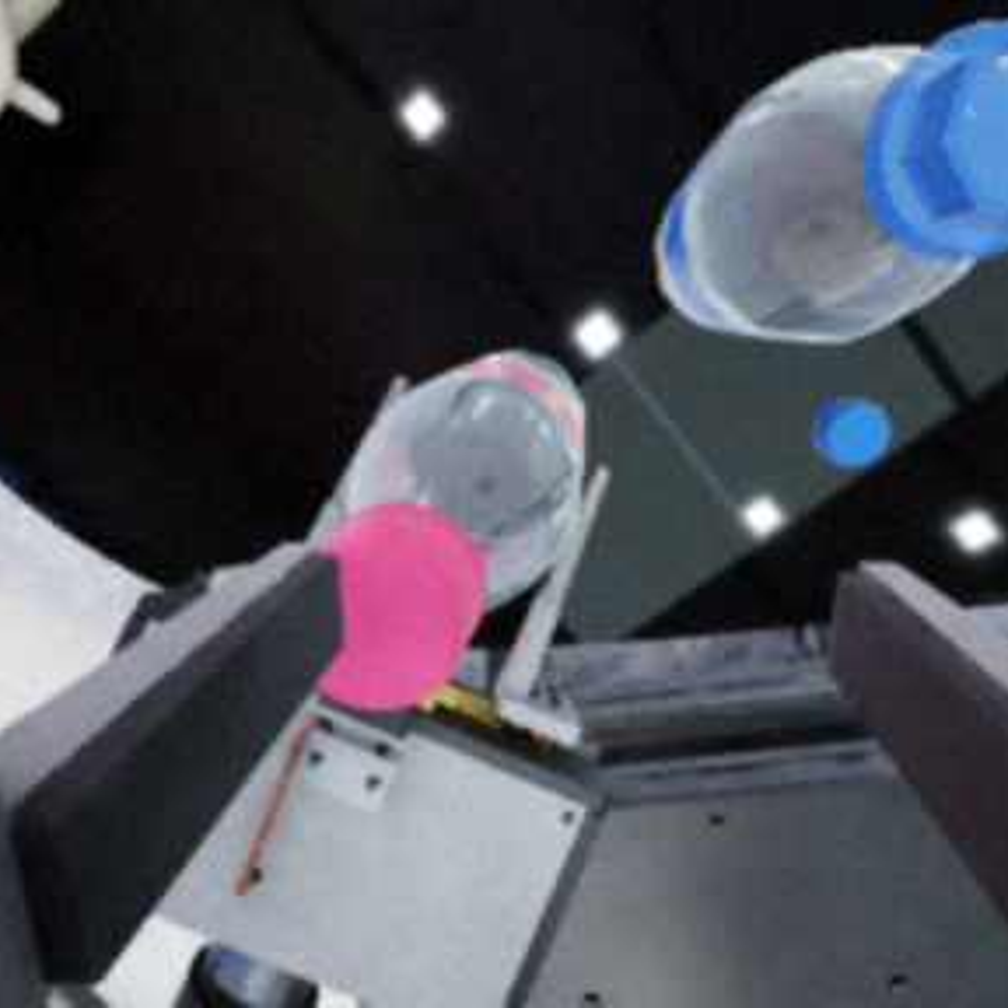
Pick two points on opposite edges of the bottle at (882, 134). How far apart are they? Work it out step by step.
True size ≈ 5.0 cm
Opposite edges: (832, 53), (969, 272)
Size in pixels = sqrt((969 - 832)^2 + (272 - 53)^2) = 258 px
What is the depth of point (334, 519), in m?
0.213
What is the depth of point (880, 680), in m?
0.065
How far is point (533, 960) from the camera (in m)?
0.200
